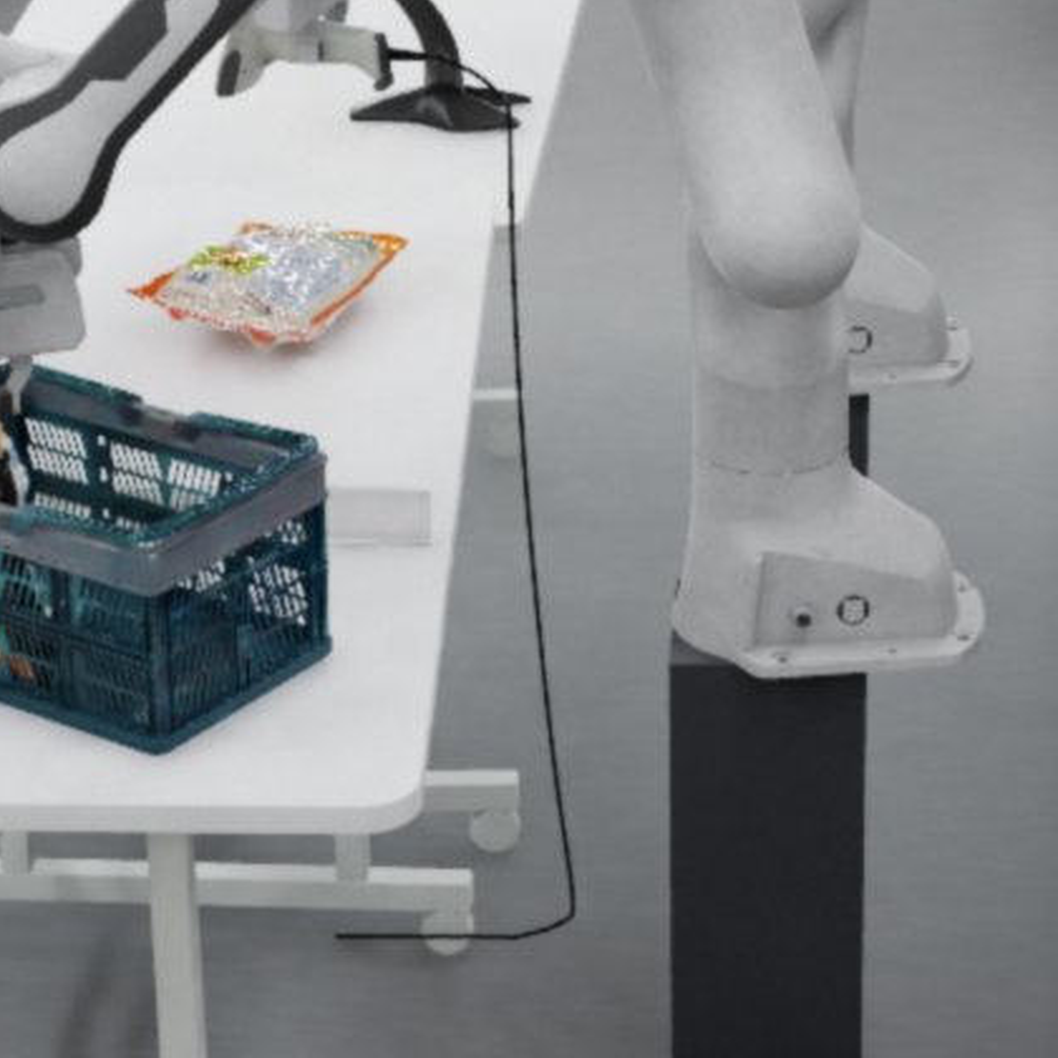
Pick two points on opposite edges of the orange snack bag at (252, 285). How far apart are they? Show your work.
Real size ≈ 19.5 cm
Endpoints: (141, 285), (367, 285)
Apparent size = 367 - 141 = 226 px
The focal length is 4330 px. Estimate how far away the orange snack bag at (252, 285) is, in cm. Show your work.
Depth = focal length * real size / apparent size = 4330 * 19.5 / 226 = 373.6 cm
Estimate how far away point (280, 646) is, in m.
3.131
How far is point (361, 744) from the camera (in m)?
2.998
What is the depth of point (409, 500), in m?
3.278
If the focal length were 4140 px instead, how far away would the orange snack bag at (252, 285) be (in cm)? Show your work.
Depth = focal length * real size / apparent size = 4140 * 19.5 / 226 = 357.2 cm
